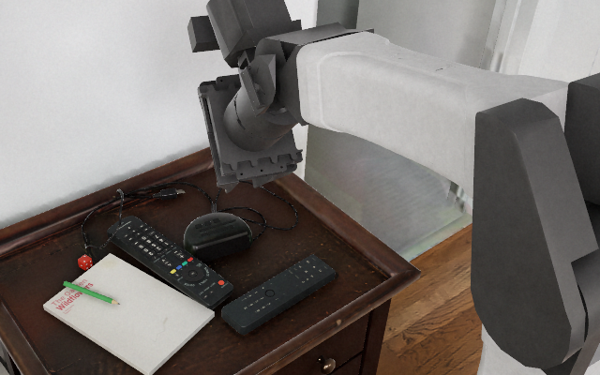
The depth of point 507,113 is 31.1cm.
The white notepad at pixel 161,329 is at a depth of 89.5cm.
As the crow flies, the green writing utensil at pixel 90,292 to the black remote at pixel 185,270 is 12.8cm.
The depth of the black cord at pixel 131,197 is 108.4cm.
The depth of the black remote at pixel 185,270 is 95.9cm.
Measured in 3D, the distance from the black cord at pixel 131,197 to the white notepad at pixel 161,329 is 26.6cm.
